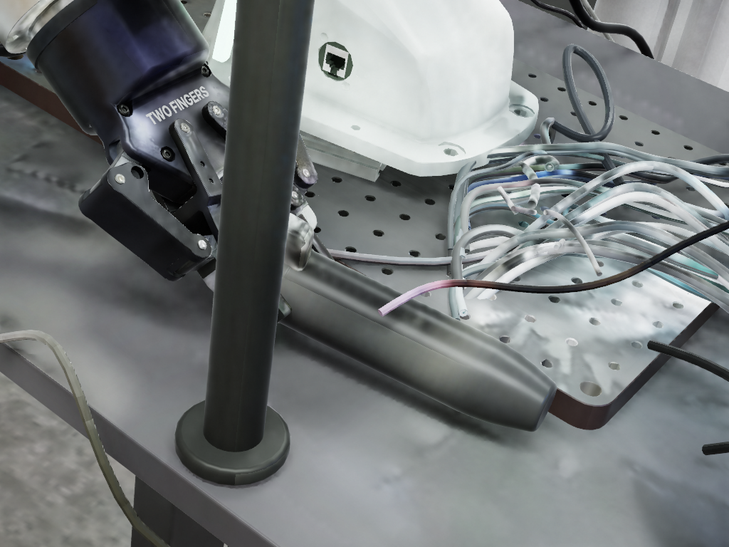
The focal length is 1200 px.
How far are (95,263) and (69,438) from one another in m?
1.047

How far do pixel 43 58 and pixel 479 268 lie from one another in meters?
0.249

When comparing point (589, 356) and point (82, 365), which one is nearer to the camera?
point (82, 365)

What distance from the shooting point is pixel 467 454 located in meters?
0.560

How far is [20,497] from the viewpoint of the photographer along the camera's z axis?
1.525 metres

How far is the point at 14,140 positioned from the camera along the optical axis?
0.719m

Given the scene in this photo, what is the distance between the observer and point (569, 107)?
0.838m

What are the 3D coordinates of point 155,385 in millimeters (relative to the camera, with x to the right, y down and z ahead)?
(-99, 53, 565)

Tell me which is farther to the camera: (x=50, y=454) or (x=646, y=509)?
(x=50, y=454)

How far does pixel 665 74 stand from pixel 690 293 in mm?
331

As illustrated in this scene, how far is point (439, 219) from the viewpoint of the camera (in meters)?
0.692

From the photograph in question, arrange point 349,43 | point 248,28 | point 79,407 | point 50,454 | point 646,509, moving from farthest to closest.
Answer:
point 50,454 > point 349,43 > point 646,509 > point 79,407 > point 248,28

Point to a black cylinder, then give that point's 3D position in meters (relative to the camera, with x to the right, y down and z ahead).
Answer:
[522, 390], at (0.071, 0.053, 0.543)

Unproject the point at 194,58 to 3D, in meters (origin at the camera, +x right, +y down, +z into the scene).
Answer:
(-0.081, -0.102, 0.569)

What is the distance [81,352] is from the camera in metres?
0.575

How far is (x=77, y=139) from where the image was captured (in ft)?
2.397

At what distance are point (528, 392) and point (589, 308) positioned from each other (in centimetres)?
11.7

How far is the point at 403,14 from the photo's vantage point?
2.206 feet
